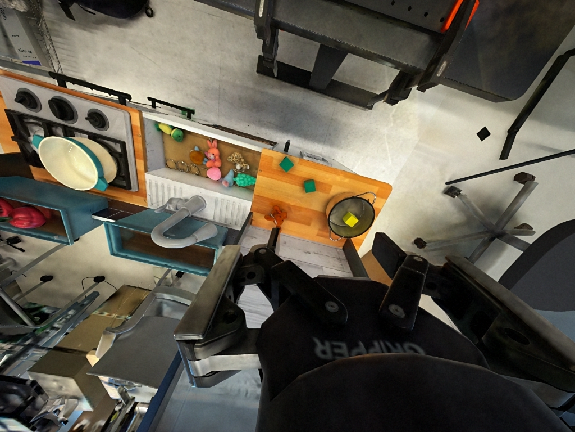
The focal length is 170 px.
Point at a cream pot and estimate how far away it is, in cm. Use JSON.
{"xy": [91, 171], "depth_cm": 46.1}
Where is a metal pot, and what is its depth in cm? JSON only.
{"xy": [345, 199], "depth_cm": 44.9}
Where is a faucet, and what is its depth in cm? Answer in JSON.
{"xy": [211, 230], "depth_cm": 40.9}
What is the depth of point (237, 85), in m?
0.866
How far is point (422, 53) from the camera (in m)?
0.266
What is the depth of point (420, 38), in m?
0.259
